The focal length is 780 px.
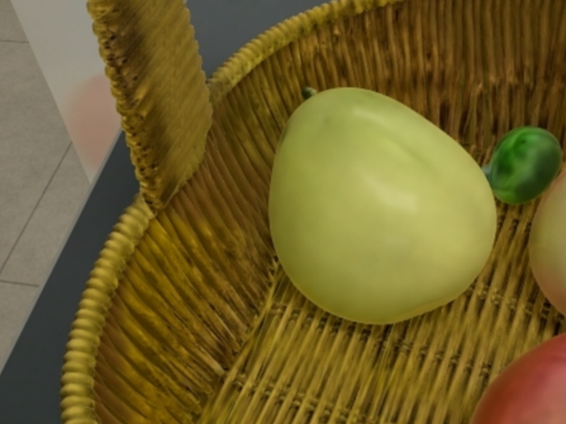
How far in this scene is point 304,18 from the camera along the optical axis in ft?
0.965

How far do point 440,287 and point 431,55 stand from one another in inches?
4.41

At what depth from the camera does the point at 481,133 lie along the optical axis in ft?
1.120

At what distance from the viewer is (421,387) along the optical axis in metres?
0.275

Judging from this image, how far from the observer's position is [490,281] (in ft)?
0.995

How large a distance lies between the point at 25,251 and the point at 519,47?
113.8 centimetres

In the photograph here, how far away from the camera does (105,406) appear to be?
8.93 inches

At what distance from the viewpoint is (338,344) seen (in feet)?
0.948

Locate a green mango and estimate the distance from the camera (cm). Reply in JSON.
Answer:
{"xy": [375, 253], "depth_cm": 25.4}

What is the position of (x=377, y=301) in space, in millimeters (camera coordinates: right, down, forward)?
(32, 30, 263)

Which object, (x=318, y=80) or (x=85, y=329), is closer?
(x=85, y=329)

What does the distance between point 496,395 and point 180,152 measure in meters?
0.117

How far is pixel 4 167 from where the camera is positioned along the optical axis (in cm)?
145.6

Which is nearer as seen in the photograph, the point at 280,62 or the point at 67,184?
the point at 280,62

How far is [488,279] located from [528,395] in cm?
10.6

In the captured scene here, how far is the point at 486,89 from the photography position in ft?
1.094

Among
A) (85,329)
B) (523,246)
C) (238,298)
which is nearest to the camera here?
(85,329)

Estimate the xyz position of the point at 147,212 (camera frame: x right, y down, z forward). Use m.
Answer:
(-0.042, 0.000, 0.242)
